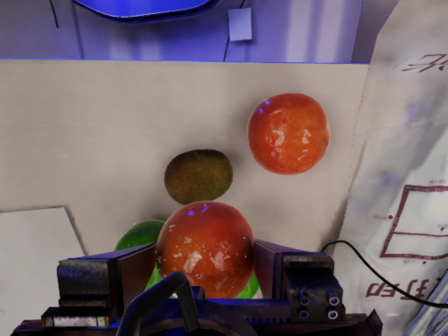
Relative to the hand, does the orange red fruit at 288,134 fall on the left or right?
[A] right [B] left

A

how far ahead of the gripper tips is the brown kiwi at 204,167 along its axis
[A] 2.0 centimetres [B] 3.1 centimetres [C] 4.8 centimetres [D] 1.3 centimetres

C

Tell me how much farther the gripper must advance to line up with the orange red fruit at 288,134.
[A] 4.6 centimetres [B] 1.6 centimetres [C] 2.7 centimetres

B

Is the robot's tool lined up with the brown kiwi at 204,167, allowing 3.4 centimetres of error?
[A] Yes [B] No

B

